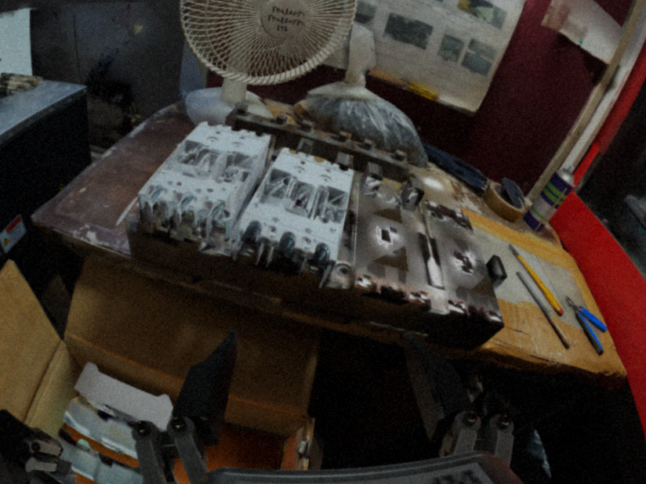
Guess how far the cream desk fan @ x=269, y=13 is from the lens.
Around 346 millimetres
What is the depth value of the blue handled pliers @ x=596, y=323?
Around 434 millimetres
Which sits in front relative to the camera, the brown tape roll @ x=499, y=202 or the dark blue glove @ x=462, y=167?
The brown tape roll
